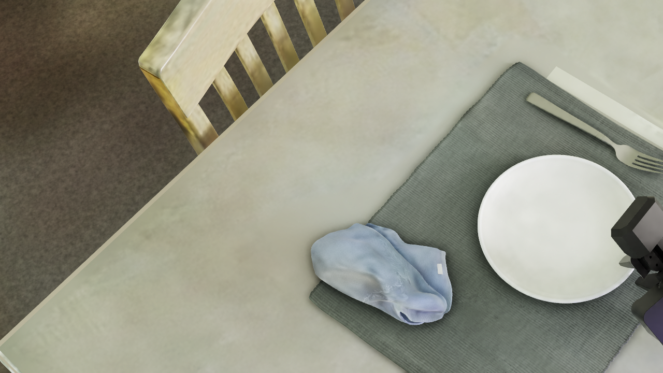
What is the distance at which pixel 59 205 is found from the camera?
7.665 ft

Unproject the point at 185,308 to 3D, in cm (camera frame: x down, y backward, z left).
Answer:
(14.7, -139.6, 17.6)

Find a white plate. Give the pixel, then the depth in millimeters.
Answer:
(531, 210), 1415 millimeters

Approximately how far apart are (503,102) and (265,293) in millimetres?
396

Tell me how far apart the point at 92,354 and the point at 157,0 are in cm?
133.7

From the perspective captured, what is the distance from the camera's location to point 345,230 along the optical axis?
1419 mm

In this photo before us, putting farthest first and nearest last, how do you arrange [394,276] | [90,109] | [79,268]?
[90,109] > [79,268] > [394,276]

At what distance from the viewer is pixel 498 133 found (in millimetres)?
1475

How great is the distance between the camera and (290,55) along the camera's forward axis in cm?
164.9

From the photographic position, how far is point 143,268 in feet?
4.67

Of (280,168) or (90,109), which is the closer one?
(280,168)

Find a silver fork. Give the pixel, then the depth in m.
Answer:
[545, 105], 1.486 m

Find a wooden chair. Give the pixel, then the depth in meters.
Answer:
(211, 28), 1.467 meters

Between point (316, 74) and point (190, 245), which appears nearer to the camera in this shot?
point (190, 245)

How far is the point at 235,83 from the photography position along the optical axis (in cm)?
244.7

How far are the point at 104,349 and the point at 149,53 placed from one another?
0.36 metres

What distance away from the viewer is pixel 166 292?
140.7cm

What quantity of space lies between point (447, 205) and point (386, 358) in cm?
21.1

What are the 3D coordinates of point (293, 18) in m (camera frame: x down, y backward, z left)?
(-0.365, -2.516, 0.082)

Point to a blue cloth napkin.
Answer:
(413, 271)

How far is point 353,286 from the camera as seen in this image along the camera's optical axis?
136.1cm
